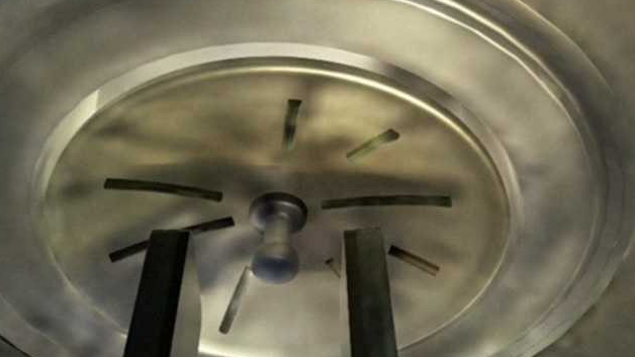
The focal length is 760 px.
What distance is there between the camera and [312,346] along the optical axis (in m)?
0.166

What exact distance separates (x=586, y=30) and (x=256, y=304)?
0.089 meters

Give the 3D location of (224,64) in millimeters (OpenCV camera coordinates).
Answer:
(-13, -16, 108)

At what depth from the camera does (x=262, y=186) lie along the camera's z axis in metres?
0.140

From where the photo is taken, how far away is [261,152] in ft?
0.432

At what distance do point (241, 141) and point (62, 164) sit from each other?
29mm

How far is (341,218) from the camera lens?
0.479 ft

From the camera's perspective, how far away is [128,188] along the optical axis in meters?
0.131

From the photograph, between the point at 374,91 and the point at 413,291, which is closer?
the point at 374,91

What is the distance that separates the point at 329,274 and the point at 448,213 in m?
0.031

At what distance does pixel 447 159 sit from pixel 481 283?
3.3 centimetres

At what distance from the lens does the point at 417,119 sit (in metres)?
0.118

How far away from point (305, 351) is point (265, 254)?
1.66 inches

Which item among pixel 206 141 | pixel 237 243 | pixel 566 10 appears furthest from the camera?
pixel 237 243

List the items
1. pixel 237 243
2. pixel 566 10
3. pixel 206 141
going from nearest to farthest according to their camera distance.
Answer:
pixel 566 10 → pixel 206 141 → pixel 237 243

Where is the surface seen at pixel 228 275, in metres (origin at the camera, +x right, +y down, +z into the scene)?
(-0.018, 0.020, 0.156)

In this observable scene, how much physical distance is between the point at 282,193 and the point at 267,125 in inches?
0.80

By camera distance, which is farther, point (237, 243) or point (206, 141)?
point (237, 243)

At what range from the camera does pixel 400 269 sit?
15.2 cm

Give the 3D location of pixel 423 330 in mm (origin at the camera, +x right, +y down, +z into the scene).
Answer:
(22, 31, 159)

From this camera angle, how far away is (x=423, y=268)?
14.8cm

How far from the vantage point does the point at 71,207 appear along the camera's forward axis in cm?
13.1

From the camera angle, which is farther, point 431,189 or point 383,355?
point 431,189
